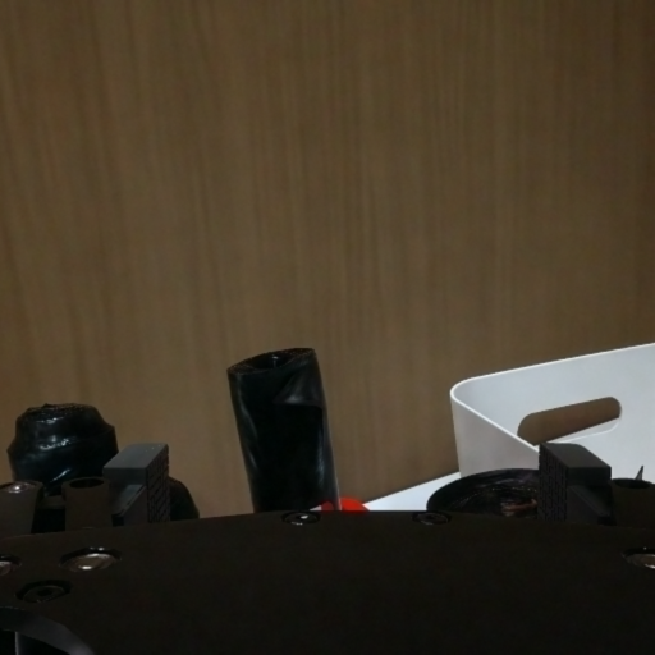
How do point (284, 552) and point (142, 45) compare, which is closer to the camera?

Point (284, 552)

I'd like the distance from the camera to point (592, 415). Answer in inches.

27 inches

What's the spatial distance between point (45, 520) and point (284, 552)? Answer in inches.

2 inches

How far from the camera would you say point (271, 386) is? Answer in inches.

13 inches

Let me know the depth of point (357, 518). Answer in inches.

4 inches

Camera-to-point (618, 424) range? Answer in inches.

20 inches

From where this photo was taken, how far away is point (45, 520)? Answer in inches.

5 inches

